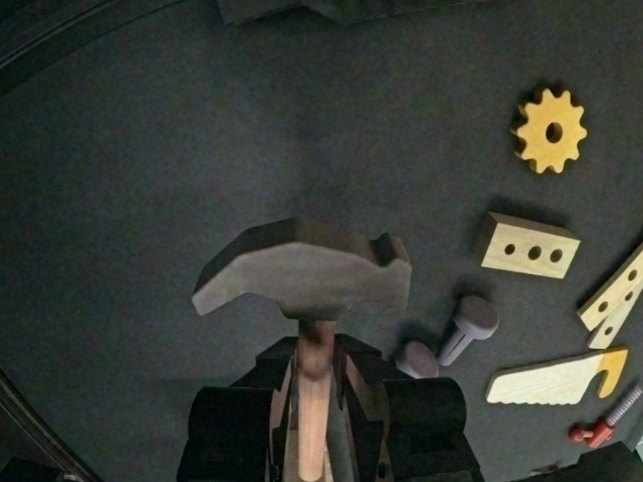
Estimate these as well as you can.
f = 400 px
Tell me the distance from the viewpoint to the red screw at (603, 432). Measure in inches. Digits only.
13.7
Tell me the distance from the viewpoint to the grey nail at (467, 320). Measure in inches. Digits only.
9.4
Tell me the distance from the viewpoint to the toy hammer at (322, 272). Measure in inches. Digits only.
4.9
Tell me the distance from the viewpoint to the toy saw at (536, 385). Measure in inches. Digits only.
12.1
Tell me the distance from the viewpoint to the wooden slab at (611, 298). Measure in inches. Digits only.
10.3
Tell me the distance from the viewpoint to the spot at pixel (168, 153). Measure in inches. Digits only.
8.2
Range to the pale block at (493, 243) (inches)? Digits only.
8.8
